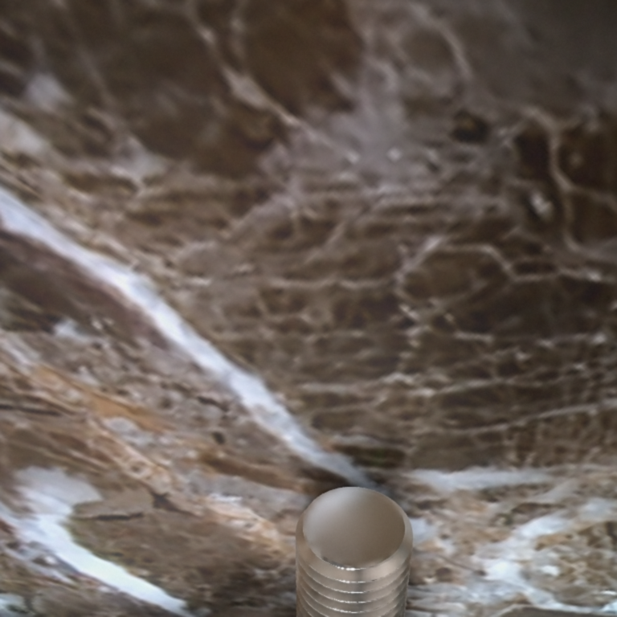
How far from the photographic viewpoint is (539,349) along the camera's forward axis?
0.293 feet

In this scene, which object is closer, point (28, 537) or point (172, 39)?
point (172, 39)

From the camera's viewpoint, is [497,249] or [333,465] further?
[333,465]

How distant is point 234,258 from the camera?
0.079 meters

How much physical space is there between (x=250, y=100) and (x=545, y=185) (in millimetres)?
31

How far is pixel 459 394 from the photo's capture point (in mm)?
93

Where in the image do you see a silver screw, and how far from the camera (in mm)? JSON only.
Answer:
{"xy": [361, 565], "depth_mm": 91}

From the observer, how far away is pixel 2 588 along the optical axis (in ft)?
0.382

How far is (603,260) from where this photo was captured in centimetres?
8.1

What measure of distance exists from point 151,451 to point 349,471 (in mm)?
27

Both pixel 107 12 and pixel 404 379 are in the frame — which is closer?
pixel 107 12

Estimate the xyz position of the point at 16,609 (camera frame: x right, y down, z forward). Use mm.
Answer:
(-48, 49, 120)

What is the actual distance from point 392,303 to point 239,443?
3.0 cm

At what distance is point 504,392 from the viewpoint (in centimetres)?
9.4

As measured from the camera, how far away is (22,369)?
0.287ft

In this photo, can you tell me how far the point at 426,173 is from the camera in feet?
0.241

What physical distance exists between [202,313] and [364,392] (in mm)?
23

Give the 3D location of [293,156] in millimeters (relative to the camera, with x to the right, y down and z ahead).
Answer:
(-1, -15, 72)
